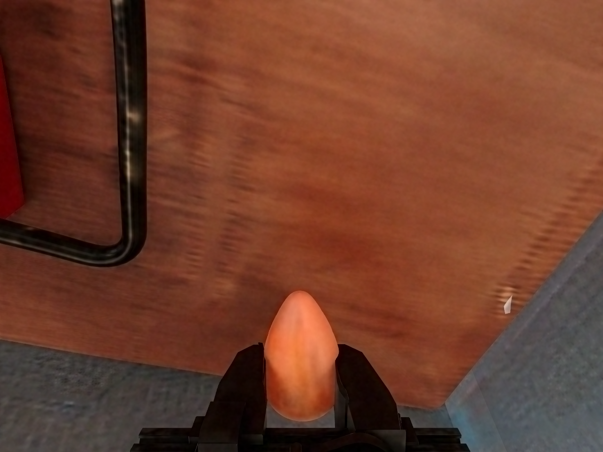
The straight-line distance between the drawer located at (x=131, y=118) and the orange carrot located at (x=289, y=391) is 10.4 cm.
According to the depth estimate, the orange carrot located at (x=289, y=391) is 13.3 cm from the camera.
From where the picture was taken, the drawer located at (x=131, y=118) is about 10.6 cm away.
